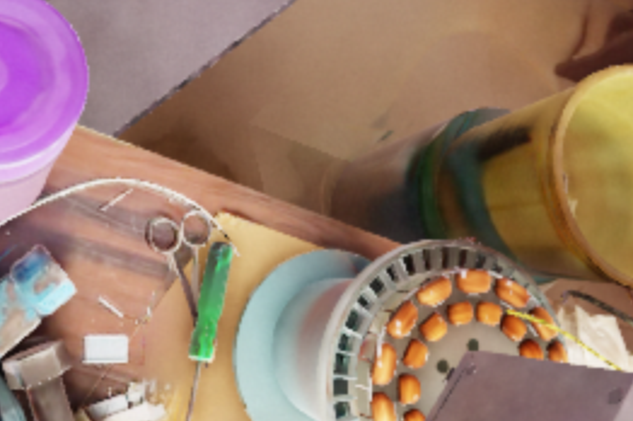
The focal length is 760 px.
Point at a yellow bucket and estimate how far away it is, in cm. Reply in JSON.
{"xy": [573, 204], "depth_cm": 113.8}
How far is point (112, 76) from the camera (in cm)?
89.9
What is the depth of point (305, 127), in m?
1.419
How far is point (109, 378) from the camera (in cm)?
52.2
